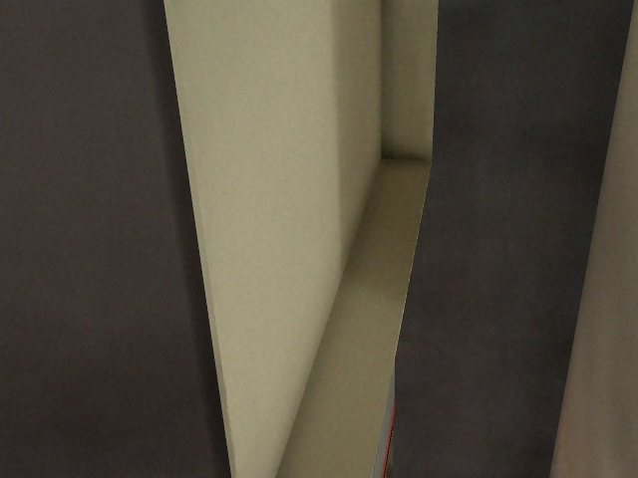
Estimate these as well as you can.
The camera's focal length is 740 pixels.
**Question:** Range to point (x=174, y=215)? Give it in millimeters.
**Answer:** Around 65 millimeters

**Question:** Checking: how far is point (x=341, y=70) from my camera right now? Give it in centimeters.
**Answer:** Around 28.2 centimeters

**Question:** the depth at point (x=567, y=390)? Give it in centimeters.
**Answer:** Around 95.6 centimeters

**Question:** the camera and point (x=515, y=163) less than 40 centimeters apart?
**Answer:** No

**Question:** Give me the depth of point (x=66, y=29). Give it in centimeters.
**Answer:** Around 5.8 centimeters

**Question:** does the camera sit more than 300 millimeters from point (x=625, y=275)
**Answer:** Yes

